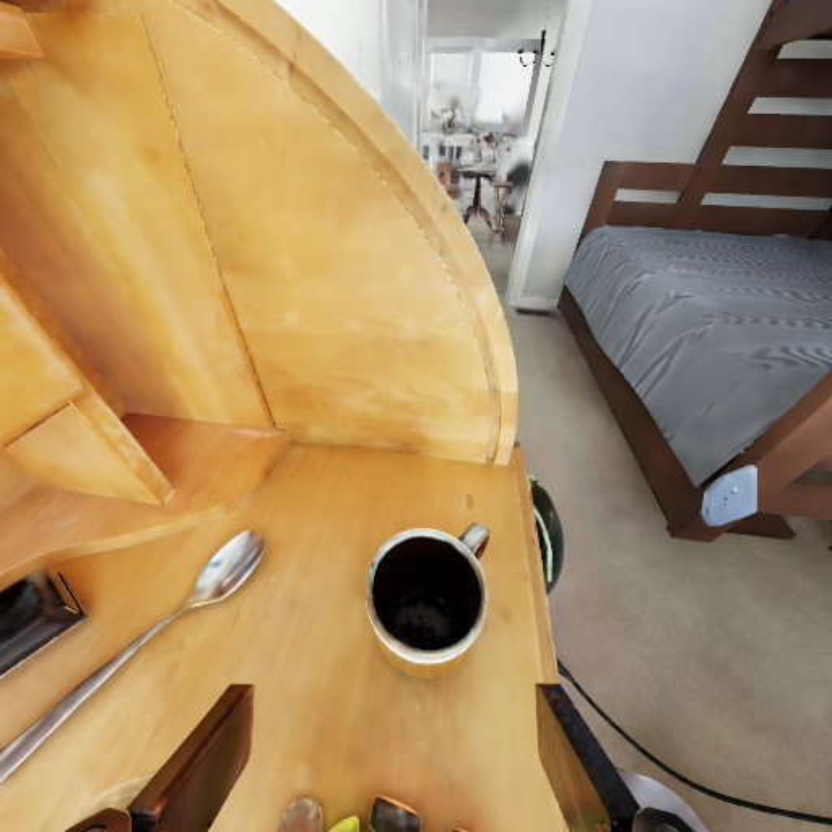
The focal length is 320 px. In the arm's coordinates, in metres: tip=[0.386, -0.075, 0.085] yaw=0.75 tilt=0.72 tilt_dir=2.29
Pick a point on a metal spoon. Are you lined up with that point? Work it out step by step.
Metal spoon: at (247, 554)
Where the gripper would land if lowered straight down: (401, 726)
Gap right in the picture ≈ -0.139 m
Gap up in the picture ≈ 0.109 m
Picture right, in the arm's axes = (cos(yaw), sin(yaw)) = (cos(0.75), sin(0.75)) = (0.732, 0.682)
Picture up, in the arm's axes = (-sin(yaw), cos(yaw)) = (-0.682, 0.732)
Move = gap right × picture right + gap up × picture up = -0.139 × (0.732, 0.682) + 0.109 × (-0.682, 0.732) = (-0.176, -0.015) m
Goal = tip + move = (0.386, -0.075) + (-0.176, -0.015) = (0.210, -0.090) m
Distance to move = √((-0.176)² + (-0.015)²) = 0.177 m
Lined up (within 0.02 m)? 0.177 ≥ 0.02, so no
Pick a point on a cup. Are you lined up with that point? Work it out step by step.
Cup: at (436, 628)
Where the gripper would land if lowered straight down: (401, 726)
Gap right in the picture ≈ 0.026 m
Gap up in the picture ≈ 0.054 m
Picture right, in the arm's axes = (cos(yaw), sin(yaw)) = (cos(0.75), sin(0.75)) = (0.732, 0.682)
Picture up, in the arm's axes = (-sin(yaw), cos(yaw)) = (-0.682, 0.732)
Move = gap right × picture right + gap up × picture up = 0.026 × (0.732, 0.682) + 0.054 × (-0.682, 0.732) = (-0.018, 0.057) m
Goal = tip + move = (0.386, -0.075) + (-0.018, 0.057) = (0.368, -0.018) m
Distance to move = √((-0.018)² + 0.057²) = 0.060 m
Lined up (within 0.02 m)? 0.060 ≥ 0.02, so no
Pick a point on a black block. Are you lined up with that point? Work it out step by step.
Black block: at (28, 621)
Where the gripper would land if lowered straight down: (401, 726)
Gap right in the picture ≈ -0.260 m
Gap up in the picture ≈ 0.051 m
Picture right, in the arm's axes = (cos(yaw), sin(yaw)) = (cos(0.75), sin(0.75)) = (0.732, 0.682)
Picture up, in the arm's axes = (-sin(yaw), cos(yaw)) = (-0.682, 0.732)
Move = gap right × picture right + gap up × picture up = -0.260 × (0.732, 0.682) + 0.051 × (-0.682, 0.732) = (-0.225, -0.140) m
Goal = tip + move = (0.386, -0.075) + (-0.225, -0.140) = (0.161, -0.215) m
Distance to move = √((-0.225)² + (-0.140)²) = 0.265 m
Lined up (within 0.02 m)? 0.265 ≥ 0.02, so no
